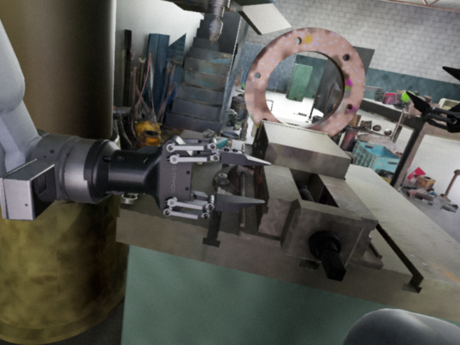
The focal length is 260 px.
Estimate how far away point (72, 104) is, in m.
0.62
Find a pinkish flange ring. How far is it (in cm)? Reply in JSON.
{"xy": [275, 50], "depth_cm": 57.1}
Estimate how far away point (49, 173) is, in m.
0.24
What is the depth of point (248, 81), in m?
0.60
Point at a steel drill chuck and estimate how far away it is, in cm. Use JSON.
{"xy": [214, 35], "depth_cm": 108.8}
